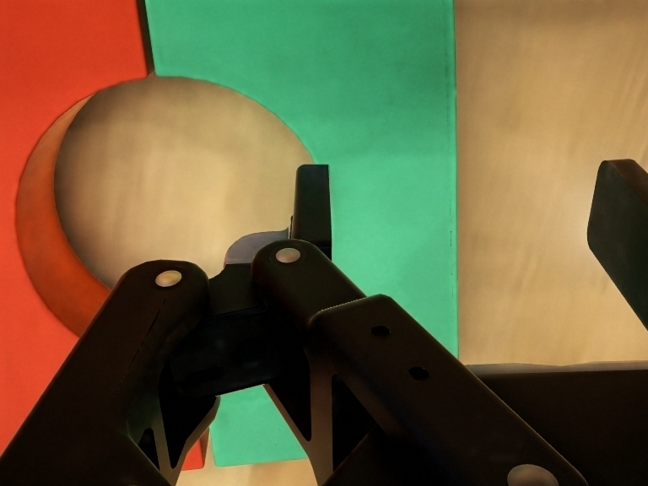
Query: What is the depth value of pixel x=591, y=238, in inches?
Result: Depth: 6.5 in.
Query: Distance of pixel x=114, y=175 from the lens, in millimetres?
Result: It's about 228 mm away.
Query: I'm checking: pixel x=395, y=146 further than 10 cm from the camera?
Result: Yes.
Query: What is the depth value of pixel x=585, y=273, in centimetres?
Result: Looks like 24.8 cm.
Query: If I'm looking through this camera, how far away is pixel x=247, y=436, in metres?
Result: The camera is 0.216 m from pixel x=247, y=436.
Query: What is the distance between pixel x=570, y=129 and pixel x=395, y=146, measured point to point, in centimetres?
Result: Looks like 7.3 cm.
